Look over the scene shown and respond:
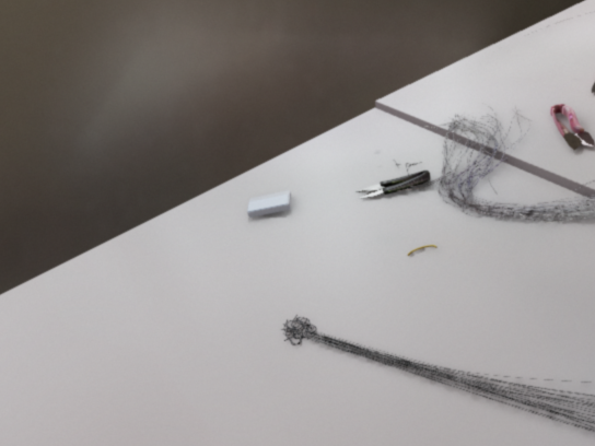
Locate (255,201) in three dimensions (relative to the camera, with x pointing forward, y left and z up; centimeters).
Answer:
(69.6, 6.3, 2.8)

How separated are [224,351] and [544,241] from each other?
34.4cm

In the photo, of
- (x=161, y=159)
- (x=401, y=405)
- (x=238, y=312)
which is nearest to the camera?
(x=401, y=405)

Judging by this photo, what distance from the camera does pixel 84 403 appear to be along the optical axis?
0.47m

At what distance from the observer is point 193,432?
0.42m

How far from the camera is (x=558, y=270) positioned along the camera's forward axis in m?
0.49

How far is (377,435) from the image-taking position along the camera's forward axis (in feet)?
1.26

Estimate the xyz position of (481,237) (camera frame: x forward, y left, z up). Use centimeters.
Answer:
(54.7, -19.4, -1.9)

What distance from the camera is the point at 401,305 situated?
1.614 ft

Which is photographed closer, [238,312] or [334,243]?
[238,312]

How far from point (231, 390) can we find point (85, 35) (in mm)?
1727

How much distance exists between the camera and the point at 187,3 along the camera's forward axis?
1.92 m

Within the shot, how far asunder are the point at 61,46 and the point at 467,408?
1855 millimetres

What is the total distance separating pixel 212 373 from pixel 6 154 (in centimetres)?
171.2

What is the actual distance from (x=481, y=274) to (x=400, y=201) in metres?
0.16

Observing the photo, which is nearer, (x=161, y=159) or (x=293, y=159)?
(x=293, y=159)

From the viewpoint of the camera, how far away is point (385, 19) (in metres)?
2.41

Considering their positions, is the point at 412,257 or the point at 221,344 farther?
the point at 412,257

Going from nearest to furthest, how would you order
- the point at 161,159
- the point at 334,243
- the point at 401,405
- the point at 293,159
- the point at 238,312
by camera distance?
the point at 401,405, the point at 238,312, the point at 334,243, the point at 293,159, the point at 161,159

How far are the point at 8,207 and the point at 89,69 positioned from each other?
637 millimetres

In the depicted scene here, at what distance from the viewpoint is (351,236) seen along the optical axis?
1.967 ft

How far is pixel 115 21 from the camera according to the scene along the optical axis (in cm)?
180.6

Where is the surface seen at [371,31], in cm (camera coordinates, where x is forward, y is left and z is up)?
(239.7, -32.5, 87.6)
